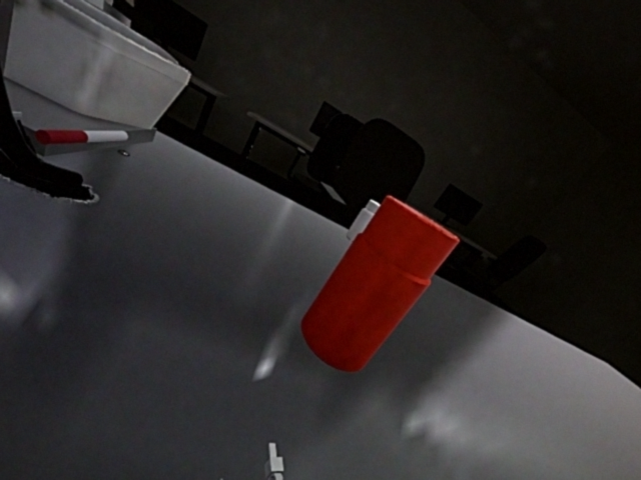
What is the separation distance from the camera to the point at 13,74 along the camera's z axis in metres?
0.252

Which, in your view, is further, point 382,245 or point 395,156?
point 395,156

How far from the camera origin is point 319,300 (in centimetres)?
17.9

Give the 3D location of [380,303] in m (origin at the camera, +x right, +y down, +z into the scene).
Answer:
(0.034, 0.036, 0.154)

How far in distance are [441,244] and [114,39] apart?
1.075 ft

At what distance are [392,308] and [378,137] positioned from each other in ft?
4.684

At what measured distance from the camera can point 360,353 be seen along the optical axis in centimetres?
16.8

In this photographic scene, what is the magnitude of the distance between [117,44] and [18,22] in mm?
74

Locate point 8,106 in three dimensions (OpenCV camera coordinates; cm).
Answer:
(-15.2, -6.5, 13.3)

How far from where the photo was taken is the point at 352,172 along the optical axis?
4.777 feet

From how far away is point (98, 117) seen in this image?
286mm

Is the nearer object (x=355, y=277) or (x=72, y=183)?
(x=355, y=277)

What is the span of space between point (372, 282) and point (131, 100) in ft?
1.082

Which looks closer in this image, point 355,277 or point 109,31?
point 355,277

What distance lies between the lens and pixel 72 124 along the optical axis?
0.794ft

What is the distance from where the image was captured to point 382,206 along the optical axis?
0.162 meters

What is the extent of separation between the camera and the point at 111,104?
28.6 cm
